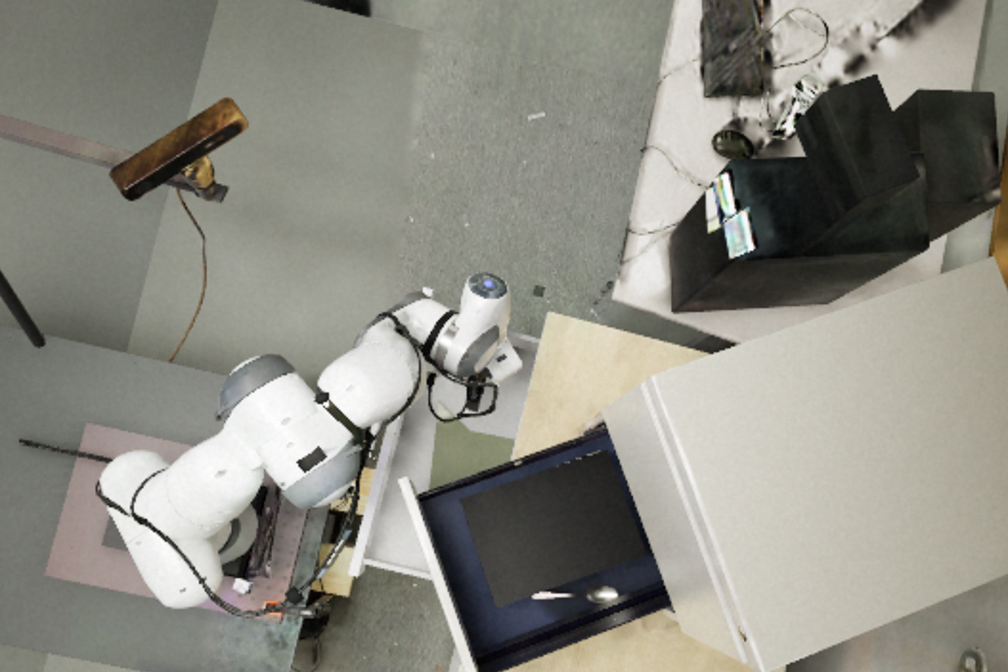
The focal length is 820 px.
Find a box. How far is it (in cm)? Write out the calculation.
Position in the image: (852, 129)
Opposite edges: (831, 90), (878, 204)
Apparent size = sqrt((878 - 831)^2 + (204 - 90)^2) = 123 px
True size: about 21.9 cm
Depth = focal length * true size / apparent size = 820 * 21.9 / 123 = 146.0 cm
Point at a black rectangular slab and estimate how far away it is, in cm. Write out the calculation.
Position in the image: (572, 523)
Opposite edges: (478, 553), (627, 501)
Apparent size = sqrt((627 - 478)^2 + (553 - 501)^2) = 158 px
True size: about 28.9 cm
Depth = focal length * true size / apparent size = 820 * 28.9 / 158 = 150.0 cm
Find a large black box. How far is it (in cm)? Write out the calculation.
Position in the image: (720, 261)
Opposite edges: (669, 238), (929, 224)
Apparent size = sqrt((929 - 669)^2 + (238 - 224)^2) = 260 px
True size: about 52.2 cm
Depth = focal length * true size / apparent size = 820 * 52.2 / 260 = 164.6 cm
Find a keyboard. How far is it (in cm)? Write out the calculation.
Position in the image: (737, 16)
Opposite edges: (704, 41), (762, 40)
Apparent size = sqrt((762 - 704)^2 + (41 - 40)^2) = 58 px
True size: about 14.2 cm
Depth = focal length * true size / apparent size = 820 * 14.2 / 58 = 200.8 cm
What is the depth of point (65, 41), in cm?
250.9
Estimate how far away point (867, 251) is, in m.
1.50
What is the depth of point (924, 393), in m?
1.02
